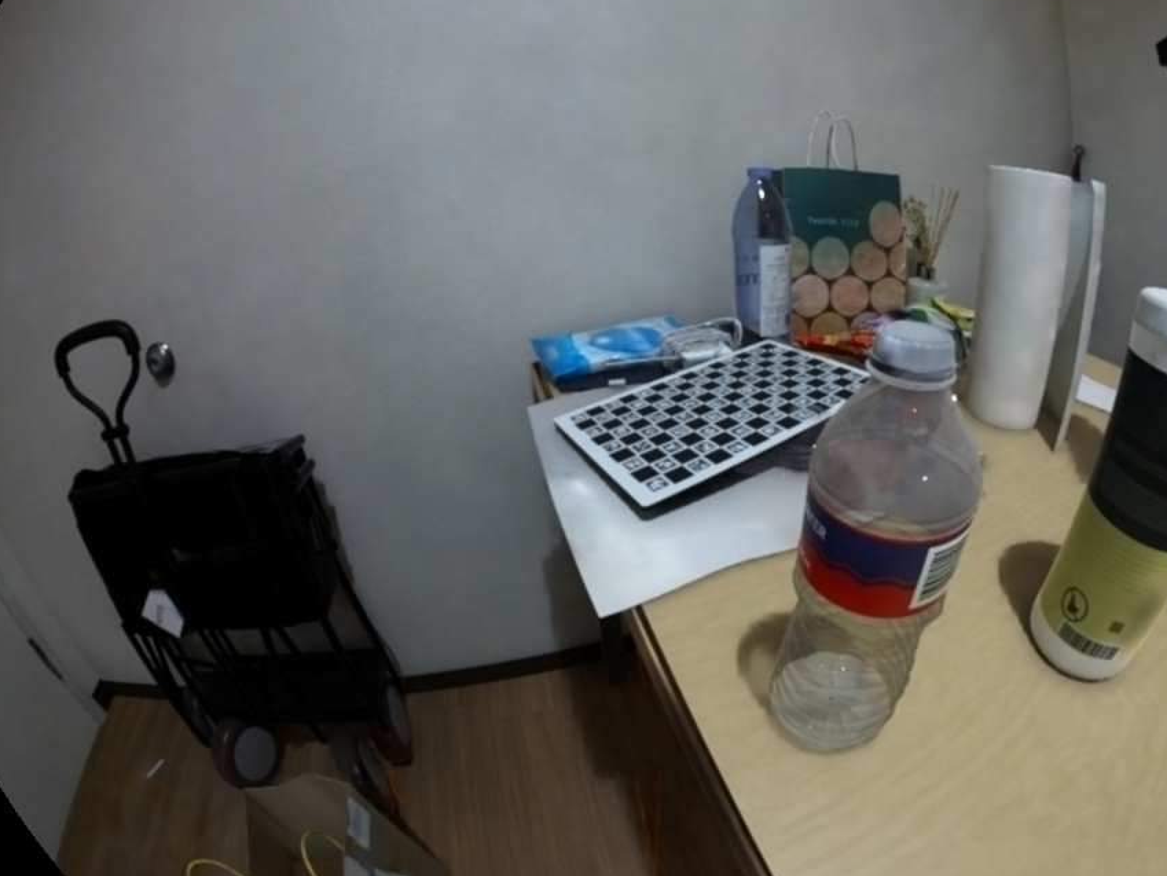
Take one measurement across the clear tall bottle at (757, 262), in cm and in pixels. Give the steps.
True size ≈ 7.7 cm
Opposite edges: (732, 264), (791, 261)
Apparent size = √((791 − 732)² + (264 − 261)²) = 59 px
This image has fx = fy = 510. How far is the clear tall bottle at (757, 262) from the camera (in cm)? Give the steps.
Distance = focal length × true size ÷ apparent size = 510 × 7.7 ÷ 59 = 66.6 cm
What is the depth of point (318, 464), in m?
0.753
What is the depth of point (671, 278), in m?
0.813
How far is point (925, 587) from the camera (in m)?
0.145
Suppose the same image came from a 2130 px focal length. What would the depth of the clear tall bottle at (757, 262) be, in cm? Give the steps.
Distance = focal length × true size ÷ apparent size = 2130 × 7.7 ÷ 59 = 278.0 cm
